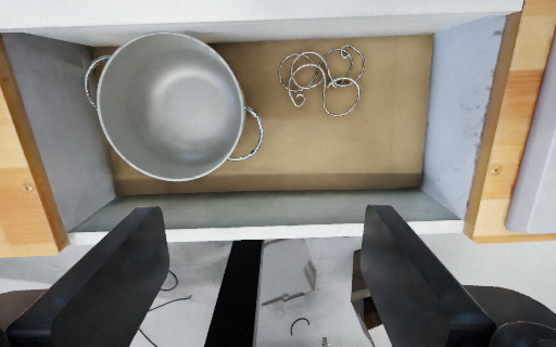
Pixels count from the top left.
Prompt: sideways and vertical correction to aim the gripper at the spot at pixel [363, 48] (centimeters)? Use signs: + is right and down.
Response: [8.5, -6.7]

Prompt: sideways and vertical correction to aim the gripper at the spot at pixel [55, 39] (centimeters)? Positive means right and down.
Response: [-17.8, -7.1]

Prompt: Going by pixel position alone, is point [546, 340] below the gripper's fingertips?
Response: yes

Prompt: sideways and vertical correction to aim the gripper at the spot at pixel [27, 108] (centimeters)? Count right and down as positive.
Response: [-17.6, -2.0]

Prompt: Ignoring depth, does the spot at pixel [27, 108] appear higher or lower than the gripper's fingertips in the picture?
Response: higher

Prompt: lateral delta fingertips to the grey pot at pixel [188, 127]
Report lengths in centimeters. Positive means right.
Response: -8.9

